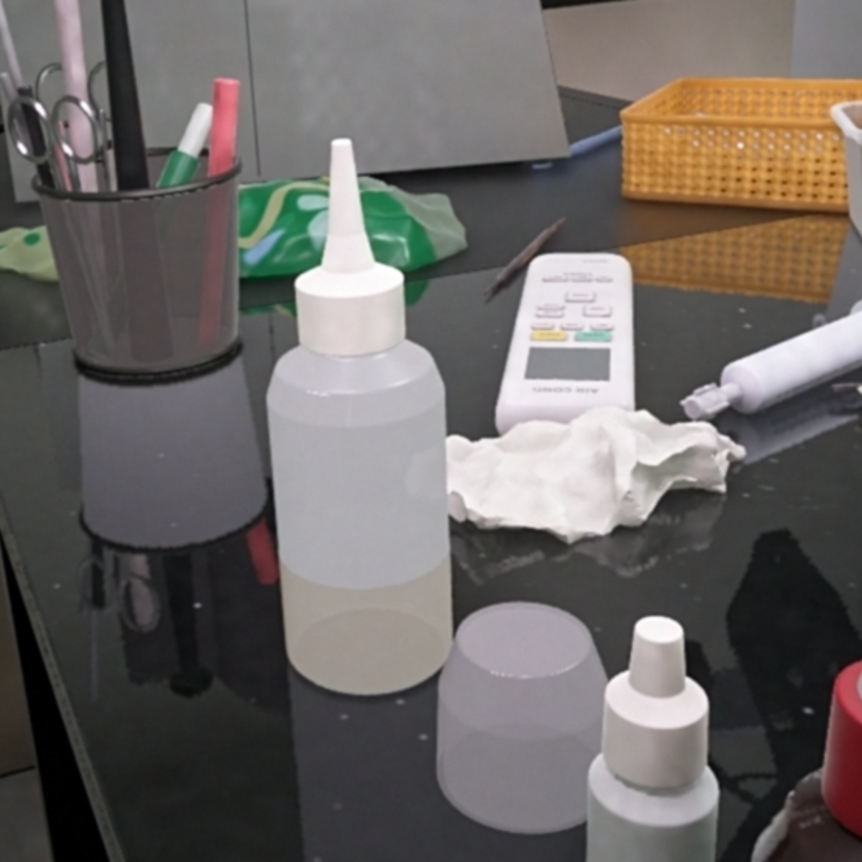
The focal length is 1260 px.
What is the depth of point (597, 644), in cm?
31.1
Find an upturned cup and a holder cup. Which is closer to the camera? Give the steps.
Upturned cup: pixel (548, 748), depth ~ 24.6 cm
Holder cup: pixel (104, 247), depth ~ 48.2 cm
Comparison: 24.6 < 48.2
Closer: upturned cup
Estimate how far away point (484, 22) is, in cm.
76.0
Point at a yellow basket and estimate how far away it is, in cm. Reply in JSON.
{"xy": [648, 169], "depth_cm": 70.0}
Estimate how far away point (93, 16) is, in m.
0.756
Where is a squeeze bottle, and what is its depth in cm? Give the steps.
Pixel: (372, 546)
Opposite edges: (277, 523), (448, 513)
Size in the image = sqrt((448 - 277)**2 + (523 - 513)**2) = 171 px
Actual size ~ 4.0 cm
Distance = focal length * actual size / size in the image = 1260 * 4.0 / 171 = 29.5 cm
